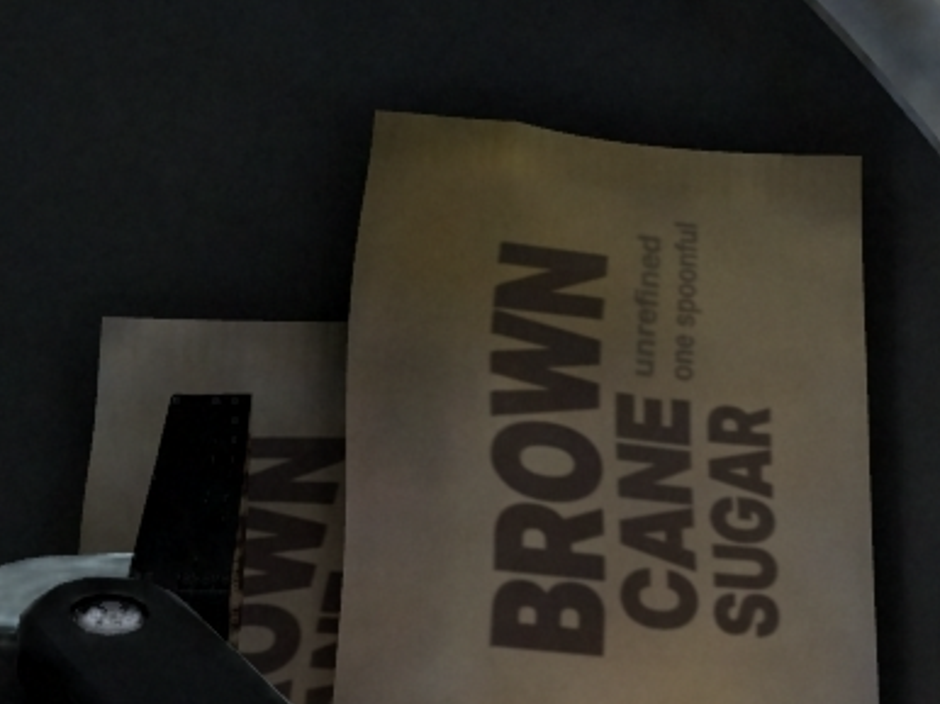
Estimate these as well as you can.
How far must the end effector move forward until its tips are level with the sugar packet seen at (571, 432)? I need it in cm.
0.7 cm
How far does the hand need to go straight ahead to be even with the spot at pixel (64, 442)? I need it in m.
0.019 m
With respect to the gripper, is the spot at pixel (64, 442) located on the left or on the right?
left
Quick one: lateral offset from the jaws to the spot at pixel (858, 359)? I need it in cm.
2.5 cm to the right
